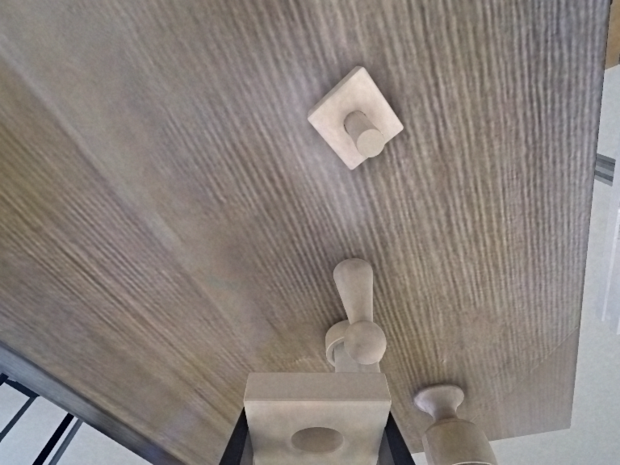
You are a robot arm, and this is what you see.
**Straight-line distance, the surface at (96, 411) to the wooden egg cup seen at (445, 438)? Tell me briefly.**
I'd say 31.5 cm.

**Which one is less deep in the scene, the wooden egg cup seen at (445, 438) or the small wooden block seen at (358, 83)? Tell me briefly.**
That's the small wooden block.

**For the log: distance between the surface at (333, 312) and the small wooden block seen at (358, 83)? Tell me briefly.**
Somewhere around 14.4 cm.

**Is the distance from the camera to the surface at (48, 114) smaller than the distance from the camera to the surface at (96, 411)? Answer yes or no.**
Yes

